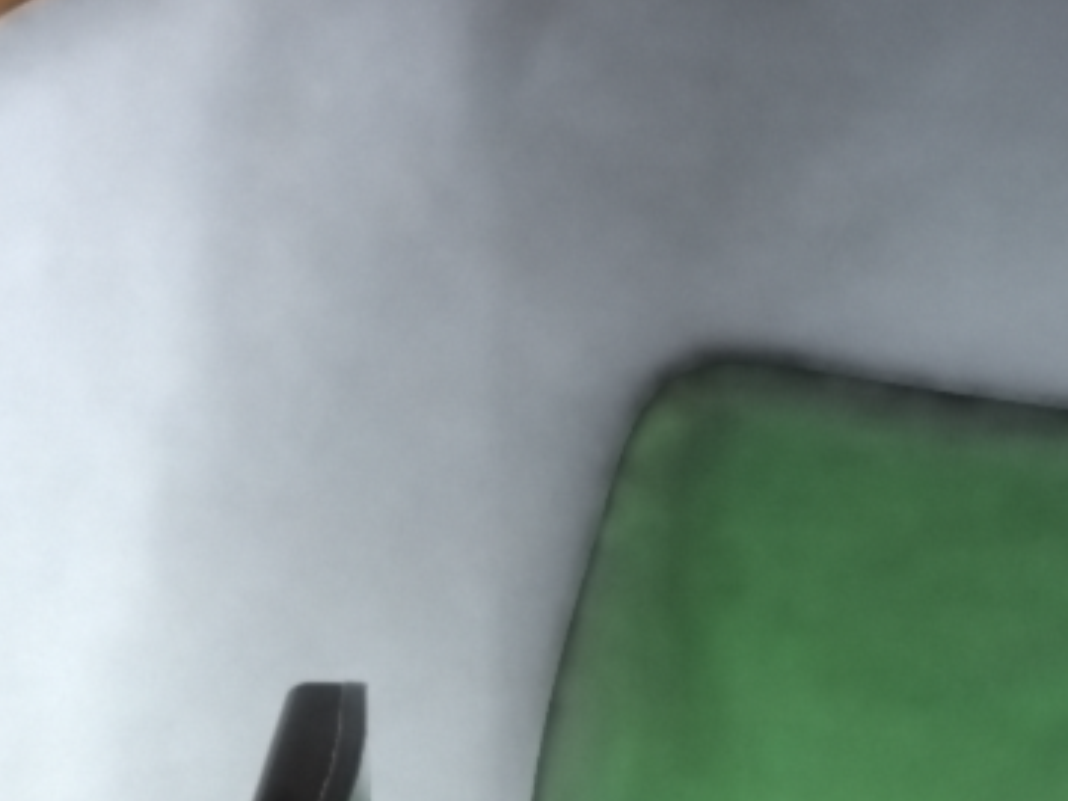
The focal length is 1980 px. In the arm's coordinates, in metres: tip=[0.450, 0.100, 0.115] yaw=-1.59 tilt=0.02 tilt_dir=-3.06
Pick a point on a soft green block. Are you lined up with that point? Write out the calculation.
Soft green block: pixel (1001, 621)
Going straight down, the gripper lands at: (760, 402)
Offset right in the image ≈ 0.028 m
Offset up in the image ≈ -0.020 m
Image right, in the arm's axes = (cos(yaw), sin(yaw)) = (cos(-1.59), sin(-1.59)) = (-0.019, -1.000)
Image up, in the arm's axes = (-sin(yaw), cos(yaw)) = (1.000, -0.019)
Move = offset right · image right + offset up · image up = 0.028 · (-0.019, -1.000) + (-0.020) · (1.000, -0.019) = (-0.021, -0.028) m
Target = tip + move = (0.450, 0.100) + (-0.021, -0.028) = (0.429, 0.072) m
Distance to move = √((-0.021)² + (-0.028)²) = 0.035 m
Lined up (within 0.02 m)? 0.035 ≥ 0.02, so no
